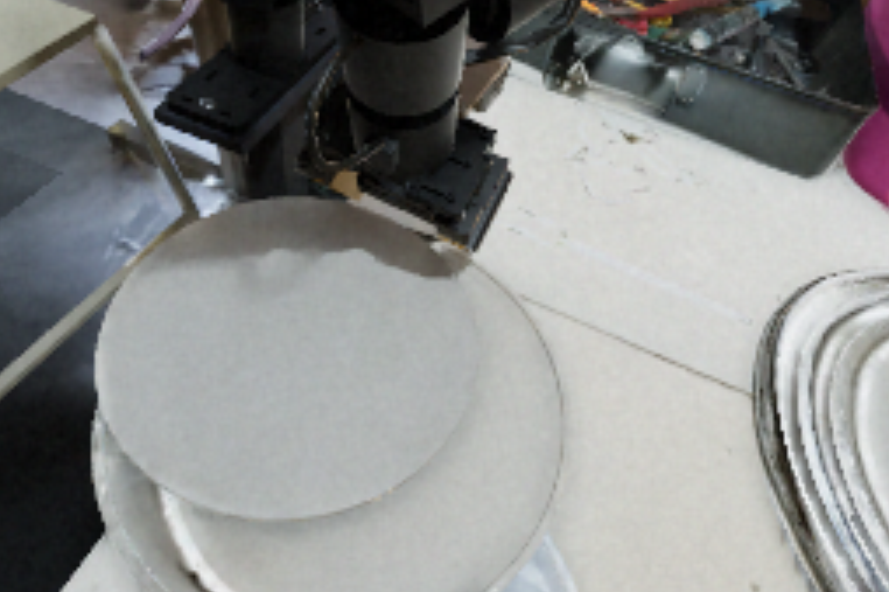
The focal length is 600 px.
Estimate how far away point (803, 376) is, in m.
0.391
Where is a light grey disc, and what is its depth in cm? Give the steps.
Pixel: (232, 404)
Endpoints: (94, 359), (478, 359)
Apparent size = 478 − 94 = 384 px
Actual size ≈ 20.8 cm
Distance from the camera = focal length × actual size / apparent size = 600 × 20.8 / 384 = 32.5 cm
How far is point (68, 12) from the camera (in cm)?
108.4
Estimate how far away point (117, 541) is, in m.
0.270
